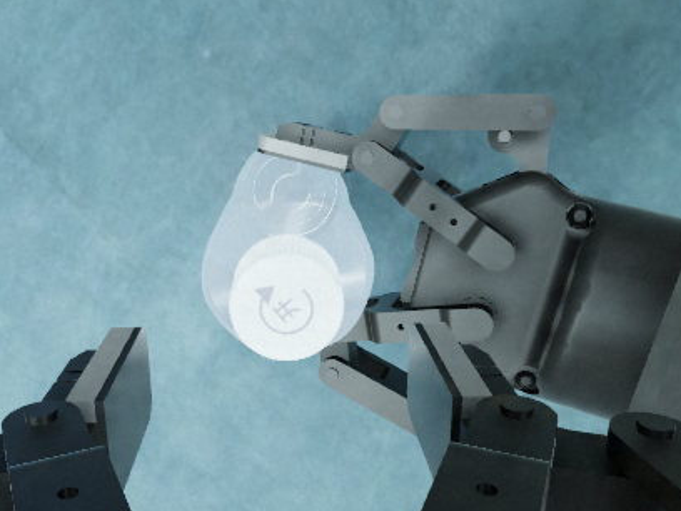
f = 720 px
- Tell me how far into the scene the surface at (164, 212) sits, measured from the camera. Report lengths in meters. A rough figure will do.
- Roughly 0.37 meters from the viewpoint.
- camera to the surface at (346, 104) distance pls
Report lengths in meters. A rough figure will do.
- It's roughly 0.36 meters from the lens.
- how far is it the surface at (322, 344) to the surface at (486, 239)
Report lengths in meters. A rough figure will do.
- About 0.09 meters, straight-line.
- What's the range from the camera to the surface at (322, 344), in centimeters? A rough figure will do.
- It's 20 centimeters away.
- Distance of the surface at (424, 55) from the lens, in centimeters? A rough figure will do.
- It's roughly 36 centimeters from the lens.
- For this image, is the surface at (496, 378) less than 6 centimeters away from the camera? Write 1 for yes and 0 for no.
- 0
